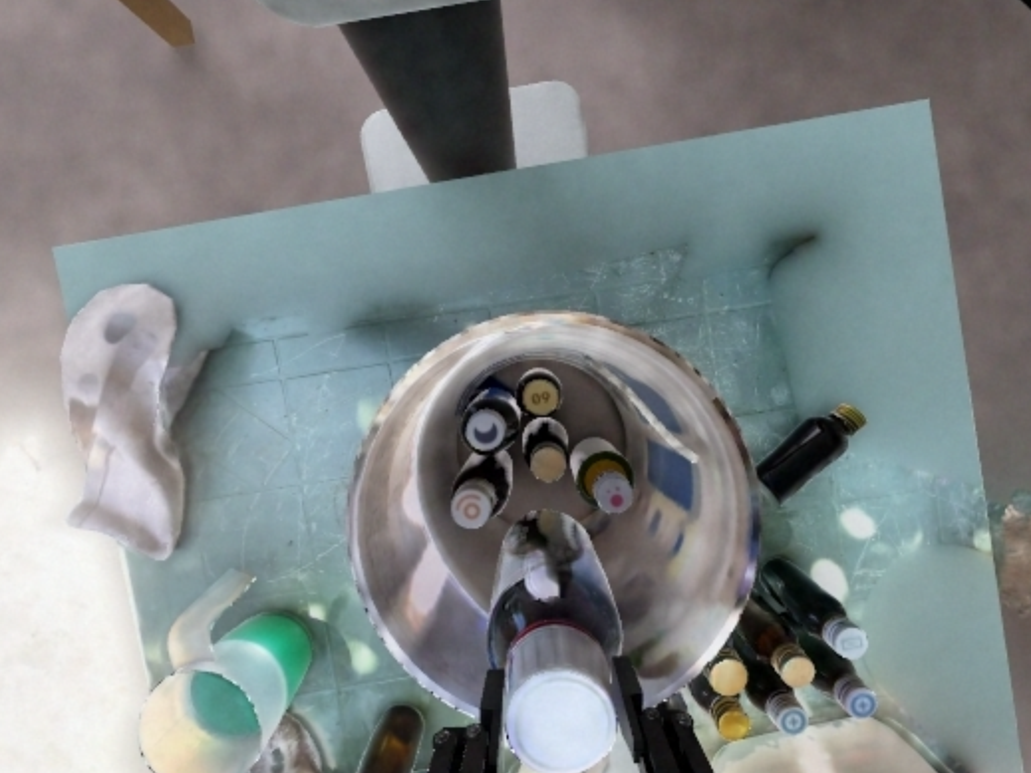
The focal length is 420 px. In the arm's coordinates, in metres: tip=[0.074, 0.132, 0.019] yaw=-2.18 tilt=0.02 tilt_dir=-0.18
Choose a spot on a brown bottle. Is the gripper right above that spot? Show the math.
Brown bottle: at (382, 760)
Going straight down, the gripper lands at: (549, 552)
Error right in the image ≈ -0.151 m
Error up in the image ≈ -0.230 m
Image right, in the arm's axes = (cos(yaw), sin(yaw)) = (cos(-2.18), sin(-2.18)) = (-0.572, -0.820)
Image up, in the arm's axes = (-sin(yaw), cos(yaw)) = (0.820, -0.572)
Move = error right * image right + error up * image up = -0.151 * (-0.572, -0.820) + (-0.230) * (0.820, -0.572) = (-0.102, 0.255) m
Target = tip + move = (0.074, 0.132) + (-0.102, 0.255) = (-0.028, 0.387) m
Length of the move = sqrt((-0.102)^2 + 0.255^2) = 0.275 m
Lined up (within 0.02 m)? 0.275 >= 0.02, so no
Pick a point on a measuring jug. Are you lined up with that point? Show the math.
Measuring jug: at (175, 734)
Going straight down, the gripper lands at: (549, 552)
Error right in the image ≈ -0.330 m
Error up in the image ≈ -0.196 m
Image right, in the arm's axes = (cos(yaw), sin(yaw)) = (cos(-2.18), sin(-2.18)) = (-0.572, -0.820)
Image up, in the arm's axes = (-sin(yaw), cos(yaw)) = (0.820, -0.572)
Move = error right * image right + error up * image up = -0.330 * (-0.572, -0.820) + (-0.196) * (0.820, -0.572) = (0.028, 0.383) m
Target = tip + move = (0.074, 0.132) + (0.028, 0.383) = (0.102, 0.515) m
Length of the move = sqrt(0.028^2 + 0.383^2) = 0.384 m
Lined up (within 0.02 m)? 0.384 >= 0.02, so no
